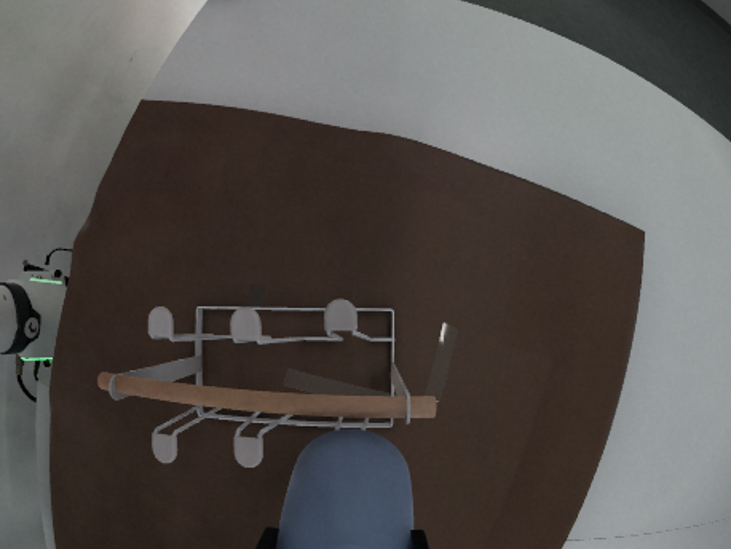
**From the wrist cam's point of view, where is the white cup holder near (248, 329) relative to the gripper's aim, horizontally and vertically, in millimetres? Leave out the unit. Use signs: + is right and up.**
(-71, 101)

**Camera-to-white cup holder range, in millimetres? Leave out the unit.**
237

